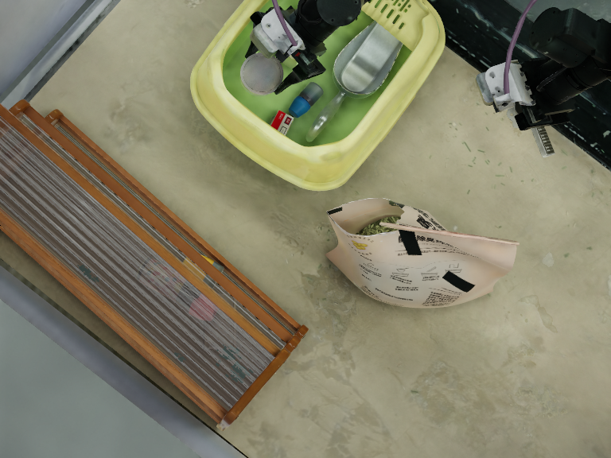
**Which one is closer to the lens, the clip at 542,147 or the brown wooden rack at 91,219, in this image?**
The brown wooden rack.

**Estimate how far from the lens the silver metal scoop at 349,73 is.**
Roughly 5.6 ft.

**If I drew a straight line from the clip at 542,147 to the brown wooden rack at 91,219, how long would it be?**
Roughly 2.1 ft.

